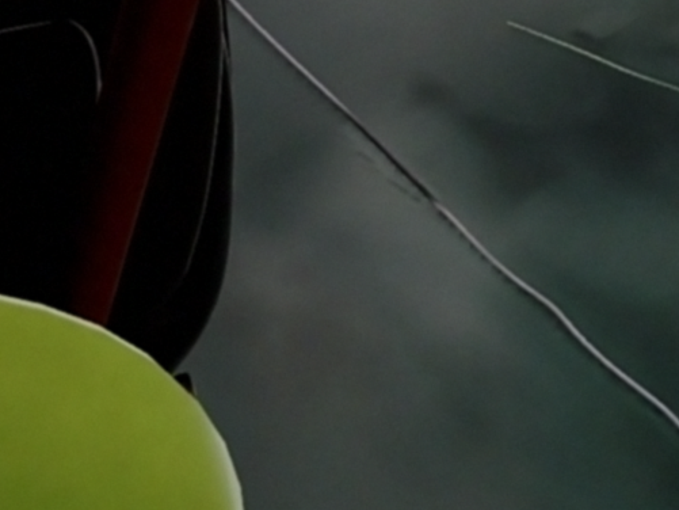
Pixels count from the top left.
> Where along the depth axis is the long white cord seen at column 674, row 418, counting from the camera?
about 1.79 meters
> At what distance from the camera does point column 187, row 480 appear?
about 0.11 meters
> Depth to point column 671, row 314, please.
about 1.99 meters
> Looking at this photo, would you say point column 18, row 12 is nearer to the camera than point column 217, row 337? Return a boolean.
true
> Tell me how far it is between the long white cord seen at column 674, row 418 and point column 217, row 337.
about 0.64 meters
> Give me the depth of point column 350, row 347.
about 1.70 meters
